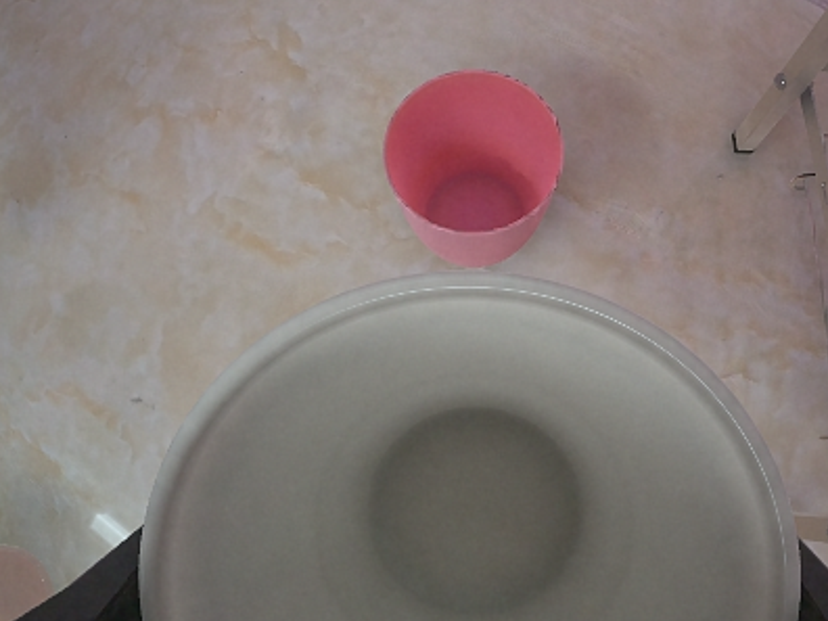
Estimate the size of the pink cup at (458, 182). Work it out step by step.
Actual size ~ 8.7 cm
Endpoints: (427, 246), (512, 77)
Size in the image = sqrt((512 - 427)**2 + (246 - 77)**2) = 189 px
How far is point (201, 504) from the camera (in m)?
0.08
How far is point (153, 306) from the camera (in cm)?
37.2
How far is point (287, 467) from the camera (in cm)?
11.4
